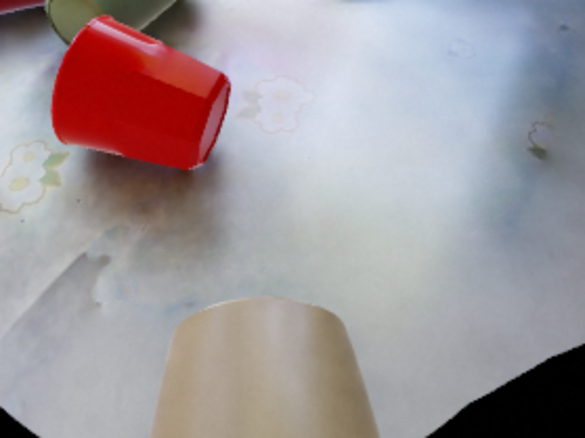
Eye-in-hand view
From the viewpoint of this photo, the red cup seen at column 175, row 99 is 199 millimetres away.
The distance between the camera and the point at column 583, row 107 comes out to 299 millimetres.
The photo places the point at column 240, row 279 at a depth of 206 millimetres.
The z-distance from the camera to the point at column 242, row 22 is 316 millimetres.
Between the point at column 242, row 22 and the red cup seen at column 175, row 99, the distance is 143 millimetres.
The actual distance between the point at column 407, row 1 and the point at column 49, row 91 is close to 261 millimetres.
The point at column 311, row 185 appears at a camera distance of 239 millimetres.
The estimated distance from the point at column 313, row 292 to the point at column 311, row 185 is 56 millimetres.
